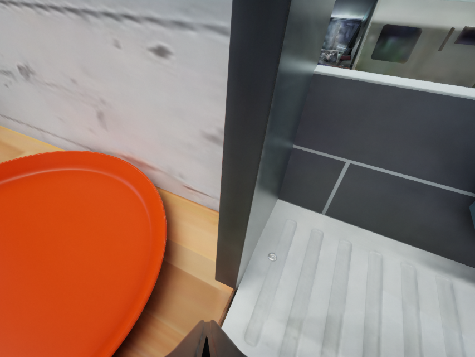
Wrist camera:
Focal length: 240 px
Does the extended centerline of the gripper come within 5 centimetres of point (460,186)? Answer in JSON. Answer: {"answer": false}
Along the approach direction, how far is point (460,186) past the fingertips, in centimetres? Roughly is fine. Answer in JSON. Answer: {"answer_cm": 5}
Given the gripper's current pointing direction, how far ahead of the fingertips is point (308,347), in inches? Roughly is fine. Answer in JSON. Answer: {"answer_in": 1}
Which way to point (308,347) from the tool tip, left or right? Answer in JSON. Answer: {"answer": "right"}
